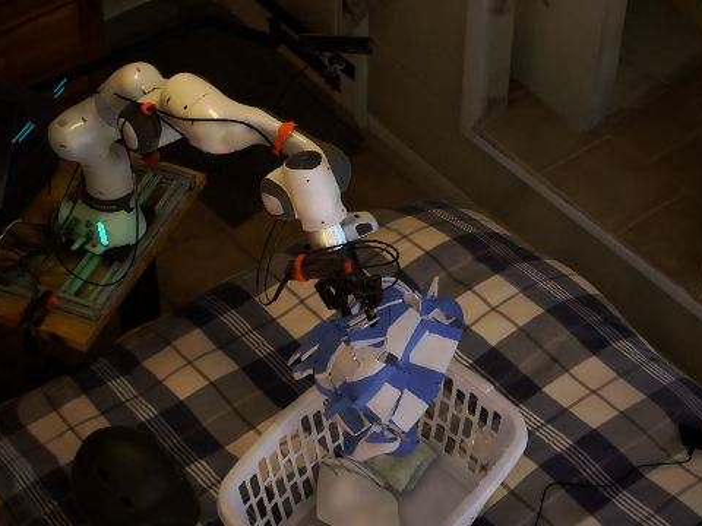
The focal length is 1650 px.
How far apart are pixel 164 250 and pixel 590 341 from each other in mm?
1609

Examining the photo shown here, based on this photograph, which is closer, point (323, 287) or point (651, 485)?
point (323, 287)

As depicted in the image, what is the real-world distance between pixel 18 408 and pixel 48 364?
15.7 cm

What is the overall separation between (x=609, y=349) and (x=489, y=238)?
0.43 meters

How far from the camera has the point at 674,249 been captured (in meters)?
4.41

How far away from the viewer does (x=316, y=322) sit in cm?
381.1

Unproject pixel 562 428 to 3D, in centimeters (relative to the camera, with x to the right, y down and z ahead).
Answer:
(45.8, 36.0, 357.8)

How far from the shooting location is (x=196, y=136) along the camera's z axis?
317.7cm

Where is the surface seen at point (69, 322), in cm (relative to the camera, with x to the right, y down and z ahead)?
(-63.5, 13.4, 372.1)

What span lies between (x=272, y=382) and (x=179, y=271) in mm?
1221

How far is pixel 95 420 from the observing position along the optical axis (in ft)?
11.87

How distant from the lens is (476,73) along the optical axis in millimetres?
4618

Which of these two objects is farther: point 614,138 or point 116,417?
point 614,138

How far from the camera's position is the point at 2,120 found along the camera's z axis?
3.88 metres

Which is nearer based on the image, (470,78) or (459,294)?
(459,294)

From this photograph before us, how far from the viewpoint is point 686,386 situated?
3689 millimetres

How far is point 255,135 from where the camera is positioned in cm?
318.6
